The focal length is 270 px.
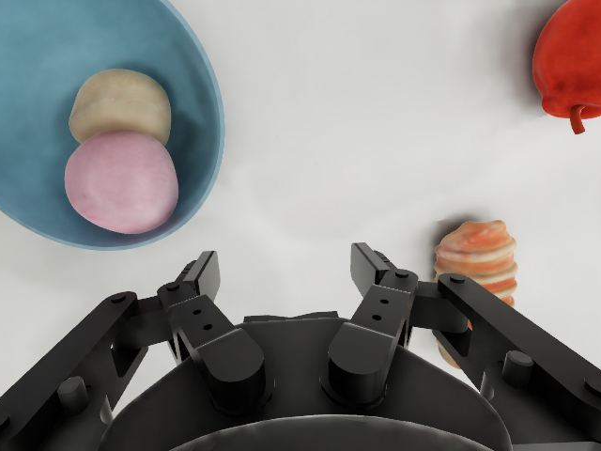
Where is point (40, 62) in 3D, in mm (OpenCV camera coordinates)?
(-168, -105, 161)

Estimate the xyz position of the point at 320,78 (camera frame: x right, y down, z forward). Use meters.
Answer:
(0.015, -0.116, 0.213)

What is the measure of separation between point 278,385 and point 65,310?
0.295 metres

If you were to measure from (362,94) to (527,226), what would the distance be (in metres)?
0.204

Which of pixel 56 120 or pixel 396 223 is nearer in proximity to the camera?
pixel 56 120

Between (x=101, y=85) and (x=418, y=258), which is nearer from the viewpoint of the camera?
(x=101, y=85)

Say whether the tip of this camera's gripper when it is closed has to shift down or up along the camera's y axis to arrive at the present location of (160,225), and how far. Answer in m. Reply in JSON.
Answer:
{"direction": "up", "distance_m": 0.021}

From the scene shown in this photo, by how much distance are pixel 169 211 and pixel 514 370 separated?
0.572 feet

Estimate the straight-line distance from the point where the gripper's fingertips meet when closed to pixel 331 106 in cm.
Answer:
13.8

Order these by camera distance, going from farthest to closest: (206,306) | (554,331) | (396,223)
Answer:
(554,331) > (396,223) > (206,306)

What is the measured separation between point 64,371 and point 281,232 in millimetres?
191

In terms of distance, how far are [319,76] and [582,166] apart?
9.81 inches

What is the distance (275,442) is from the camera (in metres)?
0.026

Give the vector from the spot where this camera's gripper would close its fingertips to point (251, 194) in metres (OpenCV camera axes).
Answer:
(-0.035, -0.047, 0.079)

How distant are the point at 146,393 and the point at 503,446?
0.240ft

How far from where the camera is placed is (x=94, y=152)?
140mm

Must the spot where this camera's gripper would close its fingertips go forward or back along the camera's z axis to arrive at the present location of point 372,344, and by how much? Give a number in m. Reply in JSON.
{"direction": "back", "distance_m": 0.092}

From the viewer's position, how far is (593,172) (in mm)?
264

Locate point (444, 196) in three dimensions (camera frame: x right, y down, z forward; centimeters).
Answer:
(12.9, -2.6, 25.5)

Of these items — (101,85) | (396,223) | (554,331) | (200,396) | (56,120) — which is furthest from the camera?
(554,331)

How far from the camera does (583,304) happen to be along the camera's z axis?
31.0 centimetres

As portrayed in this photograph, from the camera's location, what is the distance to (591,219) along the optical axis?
0.914ft

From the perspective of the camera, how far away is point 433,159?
0.798 ft

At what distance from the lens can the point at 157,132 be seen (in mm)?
174

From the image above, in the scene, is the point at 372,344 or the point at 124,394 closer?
the point at 372,344

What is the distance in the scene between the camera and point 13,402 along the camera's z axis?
56 millimetres

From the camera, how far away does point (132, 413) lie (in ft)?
0.180
